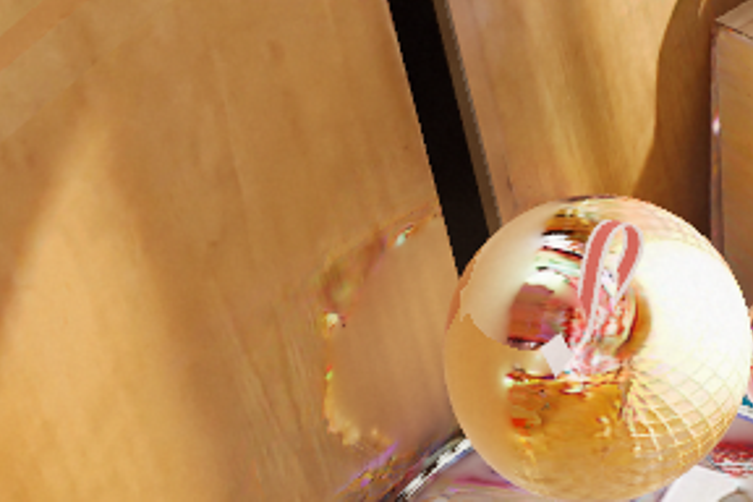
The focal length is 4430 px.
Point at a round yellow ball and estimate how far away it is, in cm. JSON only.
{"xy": [542, 317], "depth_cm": 213.8}
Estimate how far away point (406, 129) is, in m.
2.182
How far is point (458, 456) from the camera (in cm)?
228.9
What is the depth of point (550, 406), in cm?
213.6
